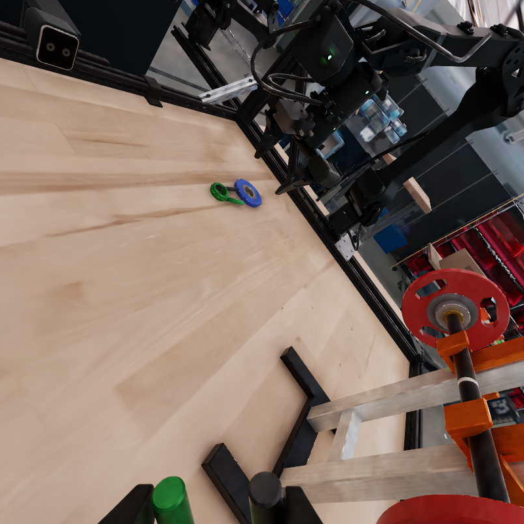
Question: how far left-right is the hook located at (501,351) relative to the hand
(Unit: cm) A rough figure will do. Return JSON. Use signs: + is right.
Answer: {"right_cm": 20}

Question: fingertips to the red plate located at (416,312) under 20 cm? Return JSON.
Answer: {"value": false}

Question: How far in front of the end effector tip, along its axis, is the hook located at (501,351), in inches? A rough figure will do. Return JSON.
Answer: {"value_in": 6}

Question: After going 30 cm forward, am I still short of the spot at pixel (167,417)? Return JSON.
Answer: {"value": false}

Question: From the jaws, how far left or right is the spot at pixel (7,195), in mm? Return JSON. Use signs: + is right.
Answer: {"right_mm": -205}

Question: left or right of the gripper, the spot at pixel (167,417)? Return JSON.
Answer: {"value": "left"}

